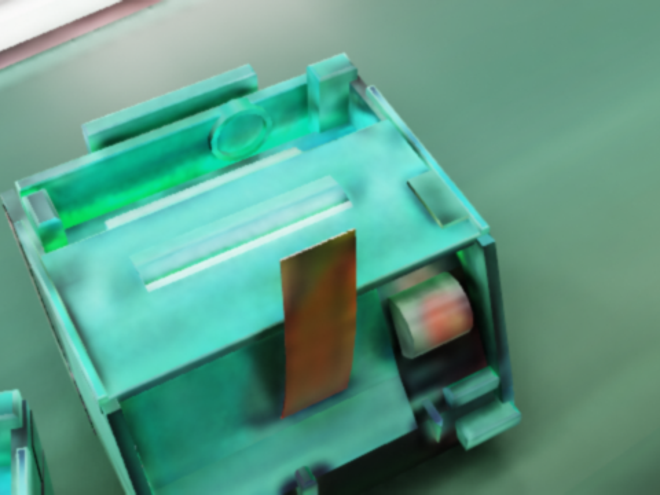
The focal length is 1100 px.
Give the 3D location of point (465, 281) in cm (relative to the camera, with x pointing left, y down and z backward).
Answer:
(-2.4, 0.6, -19.9)

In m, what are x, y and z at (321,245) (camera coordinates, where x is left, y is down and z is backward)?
(0.001, 0.000, -0.163)

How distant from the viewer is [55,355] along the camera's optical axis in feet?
0.748

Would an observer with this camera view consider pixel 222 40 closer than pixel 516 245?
No

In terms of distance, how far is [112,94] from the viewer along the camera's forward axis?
0.275 metres

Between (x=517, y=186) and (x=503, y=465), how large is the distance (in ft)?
0.237

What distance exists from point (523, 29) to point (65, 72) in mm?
120

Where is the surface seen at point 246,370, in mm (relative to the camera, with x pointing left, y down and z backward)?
(14, 21, -184)

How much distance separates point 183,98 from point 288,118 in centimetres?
2.2

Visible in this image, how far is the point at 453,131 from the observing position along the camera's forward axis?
0.880 feet

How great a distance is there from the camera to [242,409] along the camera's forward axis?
18.6 cm

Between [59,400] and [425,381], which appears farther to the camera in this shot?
[59,400]

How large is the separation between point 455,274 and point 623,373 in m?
0.052

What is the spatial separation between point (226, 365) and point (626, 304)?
0.098m

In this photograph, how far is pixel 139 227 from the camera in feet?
0.625

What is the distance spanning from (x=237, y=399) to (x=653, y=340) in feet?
0.314

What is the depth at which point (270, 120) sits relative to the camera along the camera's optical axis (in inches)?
8.50

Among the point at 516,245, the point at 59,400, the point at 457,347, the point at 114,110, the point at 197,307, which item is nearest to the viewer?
the point at 197,307

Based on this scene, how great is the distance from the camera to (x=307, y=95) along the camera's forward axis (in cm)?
21.8

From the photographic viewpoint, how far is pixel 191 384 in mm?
180

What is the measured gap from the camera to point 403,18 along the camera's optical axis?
29.4 cm

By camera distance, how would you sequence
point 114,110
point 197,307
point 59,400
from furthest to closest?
point 114,110 → point 59,400 → point 197,307

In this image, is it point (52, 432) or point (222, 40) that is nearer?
point (52, 432)
